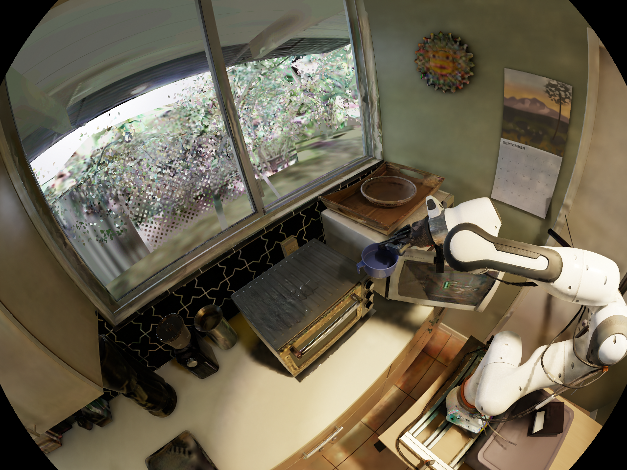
Between the coffee maker at (137, 378) and the spot at (126, 349), the nearer to the camera turns out to be the coffee maker at (137, 378).
The wall calendar at (535, 109) lies at a distance from the toaster oven at (320, 295) of about 44.1 inches.
Out of the spot at (128, 362) and the sun wall decoration at (451, 59), closest to the camera is the spot at (128, 362).
The camera is separated from the coffee grinder at (201, 355) by 28.7 inches.
The estimated depth of the spot at (362, 99) from the camera is 48.0 inches.
From the lens, the toaster oven at (320, 295) is about 29.6 inches away.
Looking through the camera, the blue cup at (386, 262) is about 26.5 inches away.
Looking through the camera, the wall calendar at (535, 109) is about 22.1 inches away.
